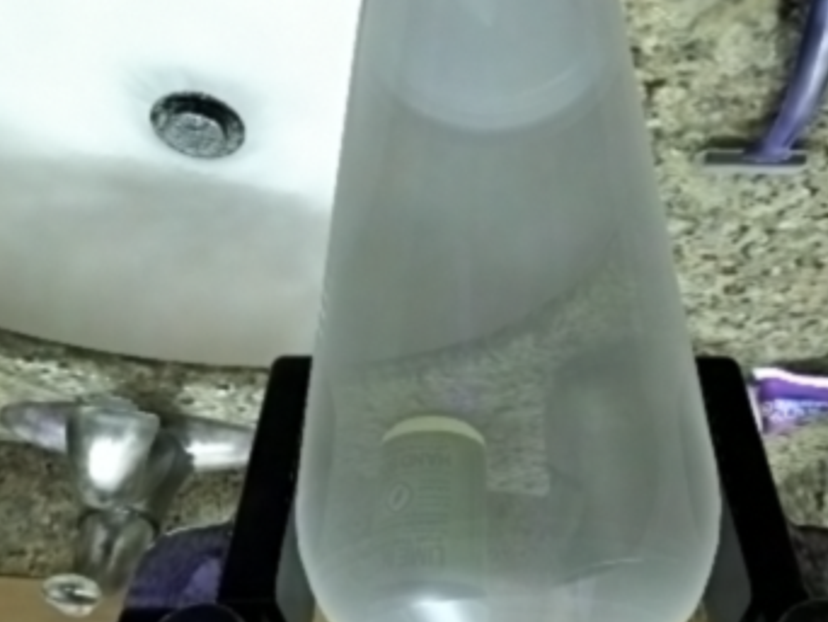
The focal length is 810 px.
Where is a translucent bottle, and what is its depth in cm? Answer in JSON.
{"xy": [499, 456], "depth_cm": 8.8}
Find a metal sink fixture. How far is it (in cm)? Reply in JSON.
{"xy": [124, 540], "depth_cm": 44.2}
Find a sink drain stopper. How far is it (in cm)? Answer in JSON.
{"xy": [199, 131], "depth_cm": 50.9}
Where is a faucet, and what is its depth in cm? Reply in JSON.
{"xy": [122, 465], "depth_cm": 36.9}
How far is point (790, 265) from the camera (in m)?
0.373
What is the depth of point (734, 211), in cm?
34.2
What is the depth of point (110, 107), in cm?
50.2
